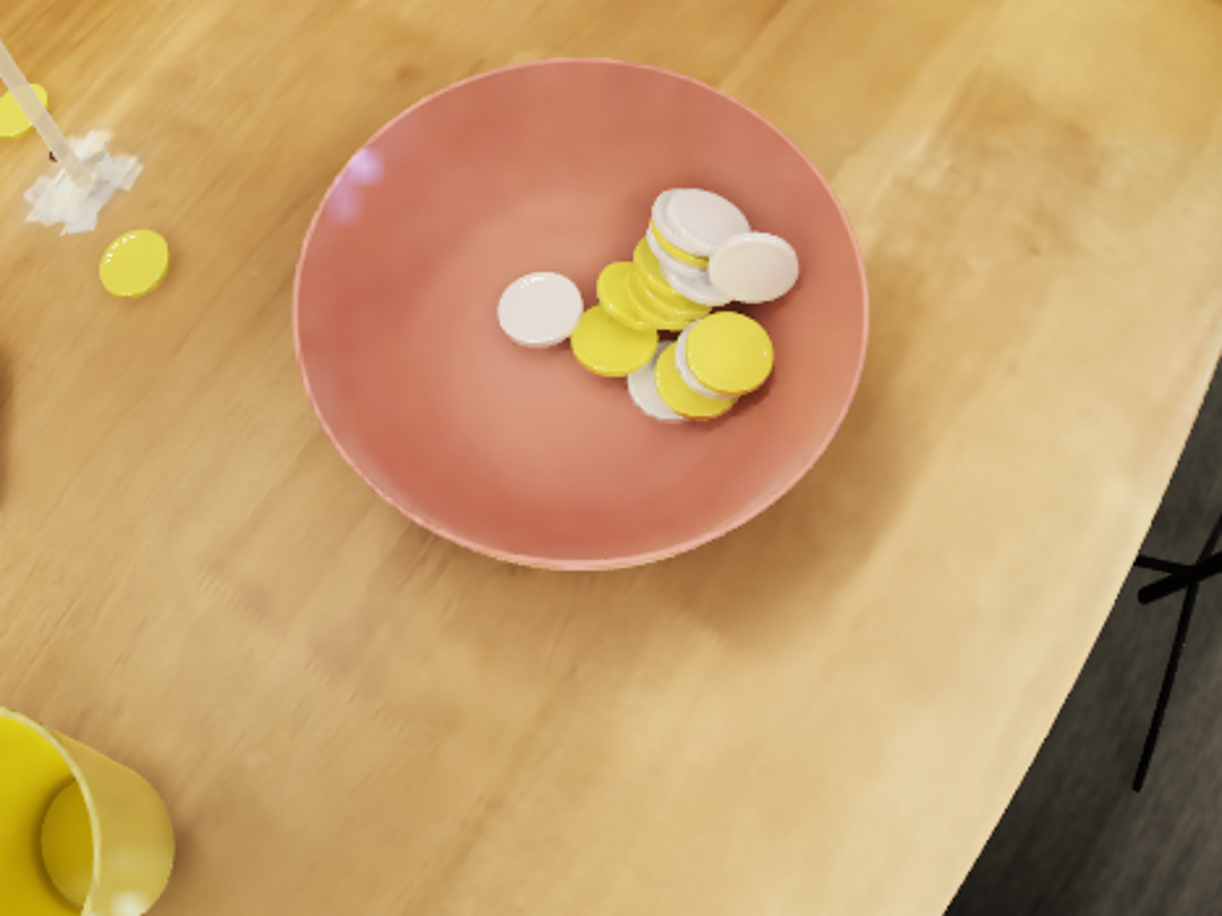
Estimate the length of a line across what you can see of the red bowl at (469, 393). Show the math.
Actual size ≈ 17.3 cm
Opposite edges: (293, 314), (868, 314)
Size in pixels = 868 - 293 = 575 px
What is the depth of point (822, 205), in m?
0.31
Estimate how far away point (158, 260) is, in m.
0.38
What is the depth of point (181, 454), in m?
0.37
